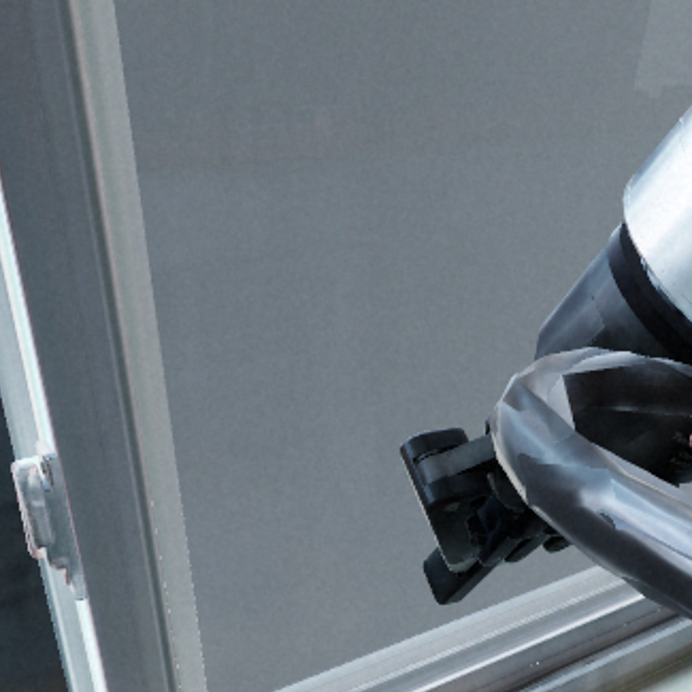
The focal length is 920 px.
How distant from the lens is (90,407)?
36.9 cm

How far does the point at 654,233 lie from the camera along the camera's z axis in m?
0.248

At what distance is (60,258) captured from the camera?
35.0 centimetres

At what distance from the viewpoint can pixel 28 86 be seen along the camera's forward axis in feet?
1.089

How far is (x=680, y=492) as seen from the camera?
83 millimetres

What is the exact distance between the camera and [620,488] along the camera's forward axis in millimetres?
84

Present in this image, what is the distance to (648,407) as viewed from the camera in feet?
0.605

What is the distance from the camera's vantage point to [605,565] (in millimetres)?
84

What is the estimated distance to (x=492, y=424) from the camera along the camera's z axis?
0.128m
